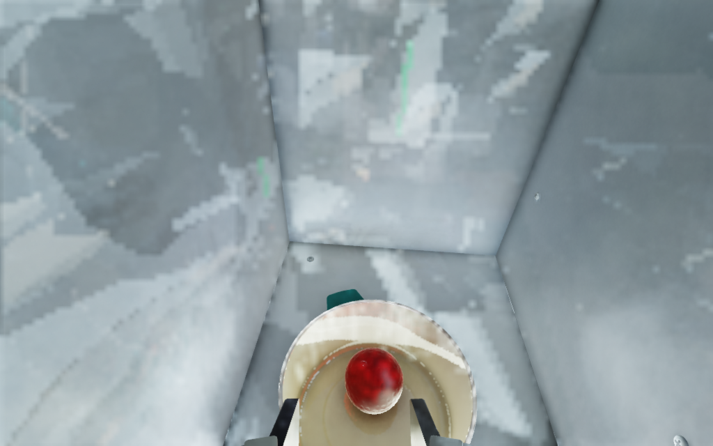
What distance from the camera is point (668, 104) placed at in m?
0.175

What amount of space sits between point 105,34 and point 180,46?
0.155 feet

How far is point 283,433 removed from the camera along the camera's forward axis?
0.122 m

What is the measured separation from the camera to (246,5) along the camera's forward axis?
23.1cm

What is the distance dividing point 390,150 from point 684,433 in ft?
0.848

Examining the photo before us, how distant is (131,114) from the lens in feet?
0.425

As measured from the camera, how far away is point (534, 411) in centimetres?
26.6

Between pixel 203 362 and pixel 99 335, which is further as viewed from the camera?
pixel 203 362

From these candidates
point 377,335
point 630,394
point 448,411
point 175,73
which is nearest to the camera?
point 175,73

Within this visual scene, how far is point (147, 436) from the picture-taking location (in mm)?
154

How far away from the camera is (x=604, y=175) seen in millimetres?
219

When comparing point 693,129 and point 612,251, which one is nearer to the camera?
point 693,129

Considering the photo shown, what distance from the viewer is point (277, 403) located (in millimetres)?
265

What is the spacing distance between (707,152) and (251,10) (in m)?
0.270

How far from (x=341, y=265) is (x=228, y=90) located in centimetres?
21.8

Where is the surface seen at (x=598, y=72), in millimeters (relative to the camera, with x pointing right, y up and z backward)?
(163, 101, -233)

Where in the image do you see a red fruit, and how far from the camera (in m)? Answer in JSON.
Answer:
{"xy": [379, 391], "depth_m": 0.236}

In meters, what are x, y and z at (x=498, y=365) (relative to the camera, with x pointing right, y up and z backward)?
(0.121, -0.121, -0.294)
